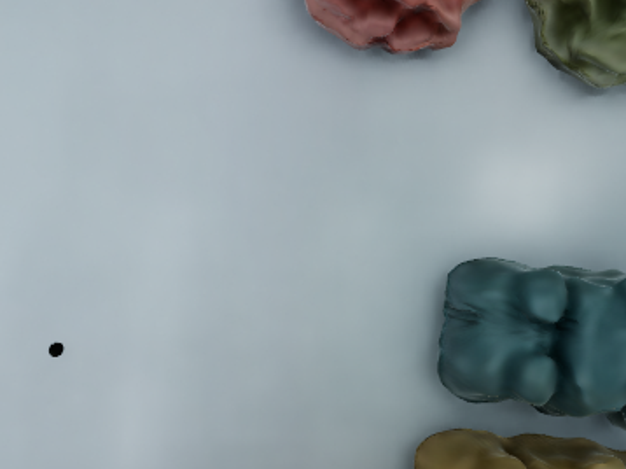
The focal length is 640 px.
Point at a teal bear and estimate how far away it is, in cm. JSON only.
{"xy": [562, 314], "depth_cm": 13.1}
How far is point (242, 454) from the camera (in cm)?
15.2
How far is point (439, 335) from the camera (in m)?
0.152
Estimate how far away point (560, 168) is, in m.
0.152
